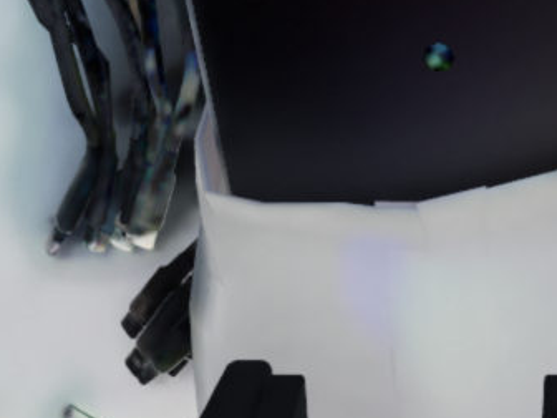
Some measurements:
Measured from the camera, the closer of the spot at (188, 352) and the spot at (325, 349) is the spot at (325, 349).
A straight line from the spot at (325, 349) to the spot at (231, 359) would be 0.017 m long.
The distance between the lens and the spot at (87, 226) is 0.287 m.
